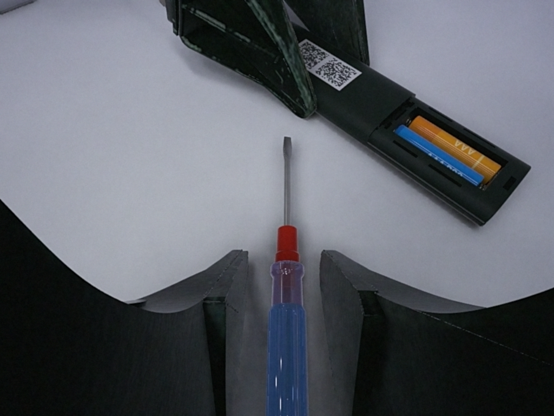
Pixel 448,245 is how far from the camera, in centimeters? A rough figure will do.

15

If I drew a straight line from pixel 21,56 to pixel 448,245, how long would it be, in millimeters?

262

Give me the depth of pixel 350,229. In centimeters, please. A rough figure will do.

15

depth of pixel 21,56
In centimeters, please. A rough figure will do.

21

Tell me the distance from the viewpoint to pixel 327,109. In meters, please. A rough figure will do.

0.17

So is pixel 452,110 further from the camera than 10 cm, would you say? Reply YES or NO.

YES

